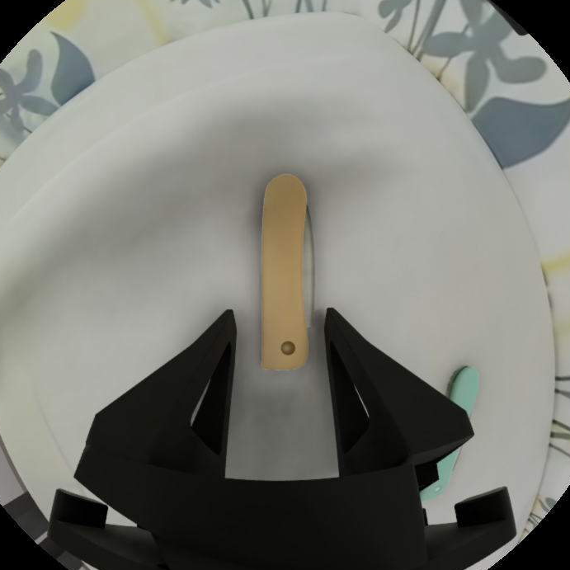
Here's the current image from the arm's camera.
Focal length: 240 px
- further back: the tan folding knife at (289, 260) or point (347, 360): The tan folding knife at (289, 260)
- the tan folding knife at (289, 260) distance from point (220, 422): 7.8 centimeters
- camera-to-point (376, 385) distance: 5.4 centimeters
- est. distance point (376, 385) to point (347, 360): 2.2 centimeters
